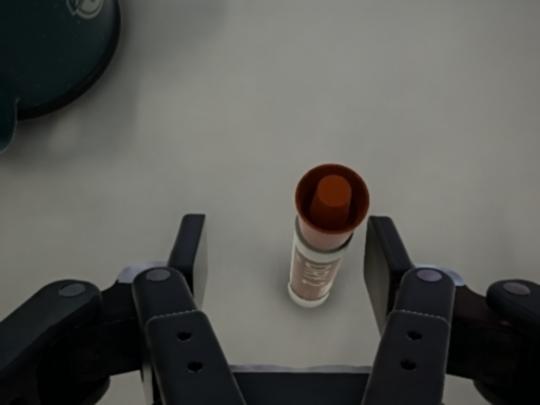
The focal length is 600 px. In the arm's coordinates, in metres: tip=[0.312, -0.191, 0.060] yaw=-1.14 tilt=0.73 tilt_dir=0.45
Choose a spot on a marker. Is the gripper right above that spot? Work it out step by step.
Marker: at (309, 271)
Where the gripper would land: (284, 288)
Offset right in the picture ≈ 0.008 m
Offset up in the picture ≈ -0.007 m, after correcting for the viewing angle (in raw pixels, the point is above the landing spot)
Picture right, in the arm's axes = (cos(yaw), sin(yaw)) = (cos(-1.14), sin(-1.14)) = (0.418, -0.909)
Picture up, in the arm's axes = (-sin(yaw), cos(yaw)) = (0.909, 0.418)
Move = offset right · picture right + offset up · picture up = 0.008 · (0.418, -0.909) + (-0.007) · (0.909, 0.418) = (-0.003, -0.010) m
Target = tip + move = (0.312, -0.191) + (-0.003, -0.010) = (0.309, -0.201) m
Distance to move = √((-0.003)² + (-0.010)²) = 0.010 m
Lined up (within 0.02 m)? 0.010 < 0.02, so yes
